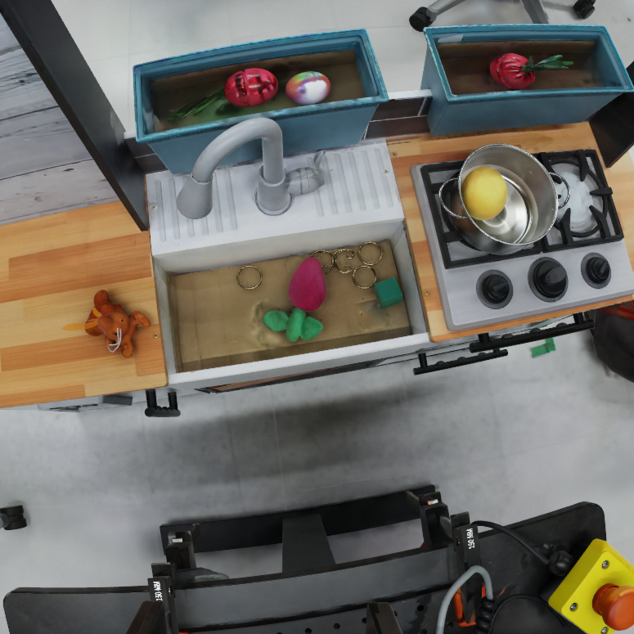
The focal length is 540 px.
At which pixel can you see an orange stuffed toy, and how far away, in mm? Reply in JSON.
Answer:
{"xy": [123, 330], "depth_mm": 601}

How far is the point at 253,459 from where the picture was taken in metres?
1.171

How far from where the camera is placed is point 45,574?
1086mm

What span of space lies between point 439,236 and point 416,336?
128mm

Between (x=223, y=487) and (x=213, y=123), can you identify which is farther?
(x=223, y=487)

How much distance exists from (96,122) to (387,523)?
3.207 feet

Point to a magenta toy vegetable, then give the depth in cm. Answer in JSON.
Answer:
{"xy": [308, 287], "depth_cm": 70.7}

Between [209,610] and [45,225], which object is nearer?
[209,610]

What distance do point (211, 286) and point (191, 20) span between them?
1044 millimetres

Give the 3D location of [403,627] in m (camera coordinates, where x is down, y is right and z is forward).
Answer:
(0.280, 0.082, 0.430)

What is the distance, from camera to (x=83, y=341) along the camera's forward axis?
62.7 centimetres

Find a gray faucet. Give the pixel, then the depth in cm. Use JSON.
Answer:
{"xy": [264, 200], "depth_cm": 63.7}

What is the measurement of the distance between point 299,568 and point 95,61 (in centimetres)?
139.2

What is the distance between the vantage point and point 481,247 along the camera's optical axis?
62.3 cm

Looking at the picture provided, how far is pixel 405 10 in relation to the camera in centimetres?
141.7

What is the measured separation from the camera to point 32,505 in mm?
1115

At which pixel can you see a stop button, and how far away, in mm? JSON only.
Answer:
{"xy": [608, 602], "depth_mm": 371}

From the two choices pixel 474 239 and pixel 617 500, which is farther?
pixel 617 500

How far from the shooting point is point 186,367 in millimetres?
716

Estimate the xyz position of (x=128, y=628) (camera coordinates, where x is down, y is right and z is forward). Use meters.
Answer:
(0.092, -0.053, 0.133)

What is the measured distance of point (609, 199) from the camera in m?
0.678

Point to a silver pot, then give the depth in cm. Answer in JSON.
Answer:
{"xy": [508, 228], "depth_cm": 64.8}

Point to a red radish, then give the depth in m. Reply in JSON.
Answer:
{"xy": [505, 65], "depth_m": 0.551}
